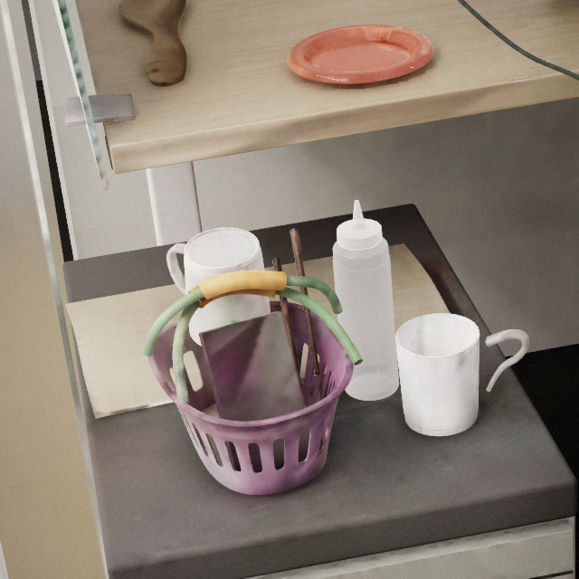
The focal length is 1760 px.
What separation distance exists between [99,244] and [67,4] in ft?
1.16

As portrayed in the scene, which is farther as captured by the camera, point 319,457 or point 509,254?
point 509,254

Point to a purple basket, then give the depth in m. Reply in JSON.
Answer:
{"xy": [329, 347], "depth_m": 1.512}

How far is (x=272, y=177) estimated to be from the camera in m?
2.48

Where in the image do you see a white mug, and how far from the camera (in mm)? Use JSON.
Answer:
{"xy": [447, 403], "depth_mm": 1497}

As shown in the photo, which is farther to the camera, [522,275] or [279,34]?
[522,275]

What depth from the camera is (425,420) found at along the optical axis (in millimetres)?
1510

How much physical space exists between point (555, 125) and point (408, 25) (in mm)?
790

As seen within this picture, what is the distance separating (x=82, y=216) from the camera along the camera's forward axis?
2.45m

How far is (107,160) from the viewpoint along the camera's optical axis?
7.933 ft

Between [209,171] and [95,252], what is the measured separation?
0.20 metres

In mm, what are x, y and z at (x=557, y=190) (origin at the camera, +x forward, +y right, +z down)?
(2569, 392, -145)

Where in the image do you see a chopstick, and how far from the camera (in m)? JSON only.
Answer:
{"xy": [313, 354], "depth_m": 1.523}

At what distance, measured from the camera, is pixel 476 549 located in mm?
1445

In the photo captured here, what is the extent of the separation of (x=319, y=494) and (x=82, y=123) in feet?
1.38

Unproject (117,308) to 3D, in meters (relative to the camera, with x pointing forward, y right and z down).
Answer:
(1.769, -0.173, 0.019)

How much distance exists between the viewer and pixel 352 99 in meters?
1.62

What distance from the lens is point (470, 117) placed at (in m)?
2.49

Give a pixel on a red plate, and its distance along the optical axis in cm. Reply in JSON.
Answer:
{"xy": [350, 45], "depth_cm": 173.4}

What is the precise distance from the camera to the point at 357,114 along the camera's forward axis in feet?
5.29

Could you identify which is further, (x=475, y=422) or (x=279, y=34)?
(x=279, y=34)
